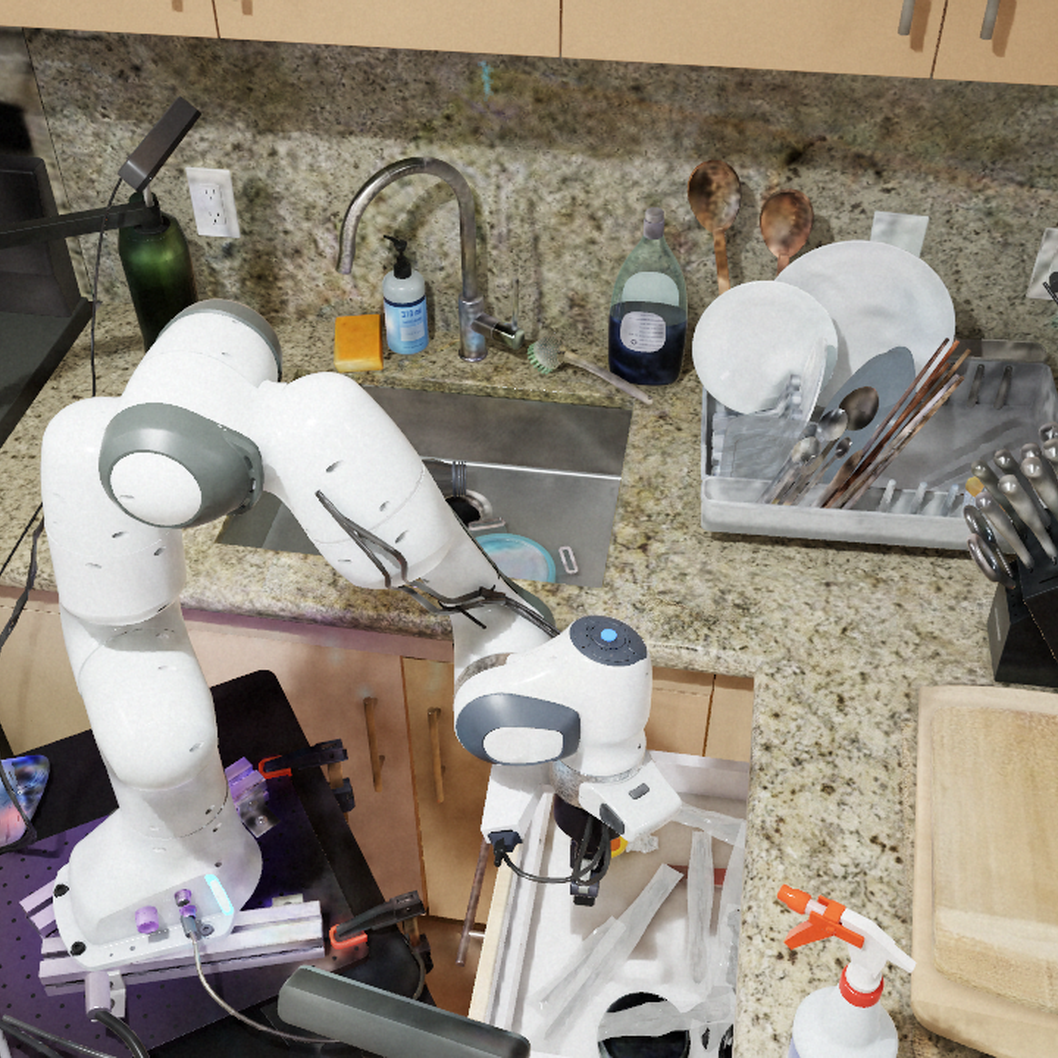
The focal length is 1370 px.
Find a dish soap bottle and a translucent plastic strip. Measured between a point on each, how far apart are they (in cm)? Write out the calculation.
Dish soap bottle: pixel (650, 321), depth: about 194.7 cm
Translucent plastic strip: pixel (694, 980), depth: about 146.8 cm
Offset in the image plane: about 78.2 cm
Depth offset = 194.7 - 146.8 = 47.9 cm
Total distance = sqrt(offset in the image plane^2 + depth offset^2) = sqrt(78.2^2 + 47.9^2) = 91.7 cm
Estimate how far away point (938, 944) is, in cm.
132.3
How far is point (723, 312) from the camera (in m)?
1.84
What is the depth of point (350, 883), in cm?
156.5
